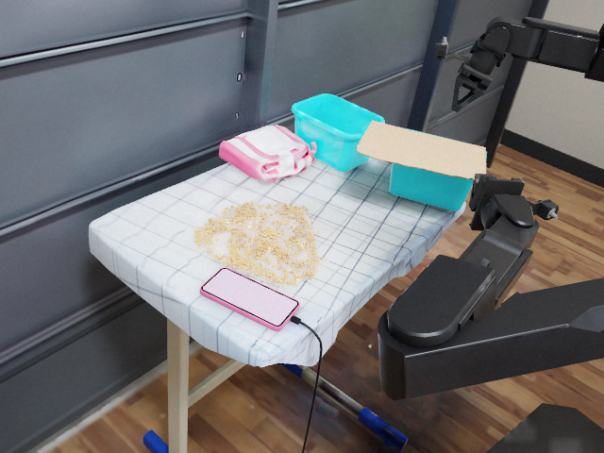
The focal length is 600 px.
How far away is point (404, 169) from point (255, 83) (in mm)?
411

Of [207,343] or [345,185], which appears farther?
[345,185]

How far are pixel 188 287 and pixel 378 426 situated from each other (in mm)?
906

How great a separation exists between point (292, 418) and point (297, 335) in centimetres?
86.8

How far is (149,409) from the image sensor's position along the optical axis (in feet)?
5.524

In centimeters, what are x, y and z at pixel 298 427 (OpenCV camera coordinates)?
(-0.9, 56.6, 169.6)

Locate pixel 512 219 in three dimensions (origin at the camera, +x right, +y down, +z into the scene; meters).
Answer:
(0.323, -0.011, 0.919)

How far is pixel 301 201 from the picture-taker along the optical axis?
1.244 metres

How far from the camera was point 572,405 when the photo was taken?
6.178 ft

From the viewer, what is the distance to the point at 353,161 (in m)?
1.358

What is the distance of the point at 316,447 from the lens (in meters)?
1.649

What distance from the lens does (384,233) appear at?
1.187 metres

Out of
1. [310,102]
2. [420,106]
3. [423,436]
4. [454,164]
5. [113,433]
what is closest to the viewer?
[454,164]

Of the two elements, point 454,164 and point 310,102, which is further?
point 310,102

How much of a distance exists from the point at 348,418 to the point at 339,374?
163 mm

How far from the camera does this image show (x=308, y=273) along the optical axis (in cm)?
104.8

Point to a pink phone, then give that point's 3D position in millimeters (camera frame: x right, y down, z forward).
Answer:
[260,301], at (-68, 121, 970)

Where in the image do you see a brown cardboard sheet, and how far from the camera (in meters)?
[426,151], 1.142 meters

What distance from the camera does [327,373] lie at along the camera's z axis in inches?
73.53
